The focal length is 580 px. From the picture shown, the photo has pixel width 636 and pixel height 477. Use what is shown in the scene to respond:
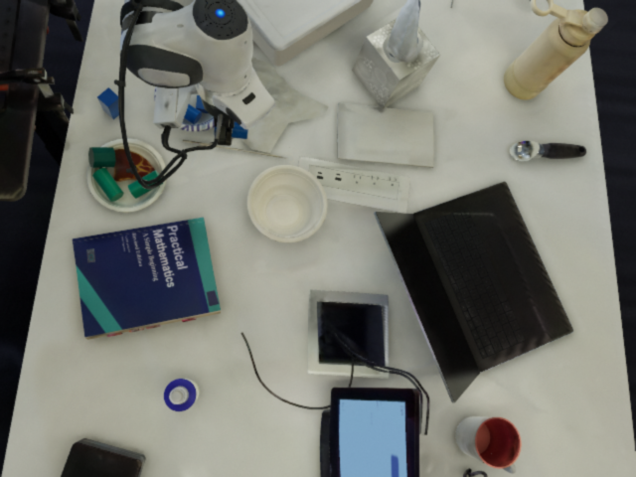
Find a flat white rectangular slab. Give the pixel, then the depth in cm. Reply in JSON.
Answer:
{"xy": [361, 126], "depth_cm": 123.3}

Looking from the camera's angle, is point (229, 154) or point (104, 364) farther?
point (229, 154)

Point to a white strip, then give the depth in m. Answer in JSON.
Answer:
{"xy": [373, 183], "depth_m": 1.214}

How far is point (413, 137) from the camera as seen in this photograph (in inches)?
49.06

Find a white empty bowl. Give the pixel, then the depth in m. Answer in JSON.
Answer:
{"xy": [273, 207], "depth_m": 1.163}

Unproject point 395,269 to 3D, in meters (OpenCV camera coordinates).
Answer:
(0.156, 0.064, 1.180)

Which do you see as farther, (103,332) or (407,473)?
(103,332)

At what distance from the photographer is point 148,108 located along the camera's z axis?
3.852 ft

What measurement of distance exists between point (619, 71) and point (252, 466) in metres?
2.11

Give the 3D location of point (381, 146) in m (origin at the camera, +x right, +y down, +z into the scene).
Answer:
(0.133, -0.194, 1.229)

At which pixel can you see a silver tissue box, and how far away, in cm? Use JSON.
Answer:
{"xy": [403, 63], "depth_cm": 114.3}

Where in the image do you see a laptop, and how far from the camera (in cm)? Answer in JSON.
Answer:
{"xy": [478, 307], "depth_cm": 117.4}

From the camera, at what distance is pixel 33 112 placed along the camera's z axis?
99.1 cm

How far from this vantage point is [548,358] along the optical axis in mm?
1189

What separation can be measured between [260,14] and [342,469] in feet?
2.80

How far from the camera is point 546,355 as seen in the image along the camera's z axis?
119.0cm

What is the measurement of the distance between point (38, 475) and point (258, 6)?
93.9cm

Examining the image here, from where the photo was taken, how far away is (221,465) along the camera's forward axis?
3.425ft

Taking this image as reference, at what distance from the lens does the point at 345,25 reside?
1.29 meters

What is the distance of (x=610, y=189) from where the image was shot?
2174mm

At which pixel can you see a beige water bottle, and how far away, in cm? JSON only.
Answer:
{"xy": [544, 58], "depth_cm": 117.8}

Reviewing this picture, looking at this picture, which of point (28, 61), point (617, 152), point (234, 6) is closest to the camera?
point (234, 6)

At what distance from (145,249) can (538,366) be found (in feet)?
2.65
